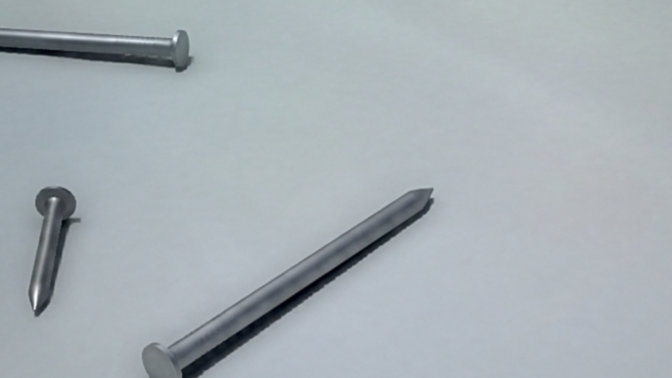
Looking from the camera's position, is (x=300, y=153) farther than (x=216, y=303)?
Yes

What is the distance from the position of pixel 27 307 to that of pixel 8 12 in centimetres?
10.2

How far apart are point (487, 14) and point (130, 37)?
67 millimetres

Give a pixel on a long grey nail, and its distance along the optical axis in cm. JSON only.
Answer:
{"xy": [311, 269], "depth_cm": 21.1}

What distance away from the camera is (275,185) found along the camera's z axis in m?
0.237

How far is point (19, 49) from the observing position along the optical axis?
0.283 meters

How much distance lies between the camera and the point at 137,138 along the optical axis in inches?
9.92

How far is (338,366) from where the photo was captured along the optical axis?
19.8 centimetres

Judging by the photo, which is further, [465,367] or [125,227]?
[125,227]

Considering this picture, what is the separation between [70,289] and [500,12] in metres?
0.111

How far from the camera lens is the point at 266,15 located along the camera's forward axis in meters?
0.291

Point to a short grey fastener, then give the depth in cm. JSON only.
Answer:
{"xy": [63, 202], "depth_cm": 22.8}

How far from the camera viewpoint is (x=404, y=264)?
0.713 feet

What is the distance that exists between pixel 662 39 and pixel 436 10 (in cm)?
4.3

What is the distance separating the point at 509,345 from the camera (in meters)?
0.200

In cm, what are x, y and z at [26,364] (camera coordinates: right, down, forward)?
(-4.1, 2.3, 20.1)

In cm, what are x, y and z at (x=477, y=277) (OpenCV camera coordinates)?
(2.0, 1.3, 21.4)

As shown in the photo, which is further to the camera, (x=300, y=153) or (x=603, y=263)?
(x=300, y=153)

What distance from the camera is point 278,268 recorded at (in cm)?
21.8
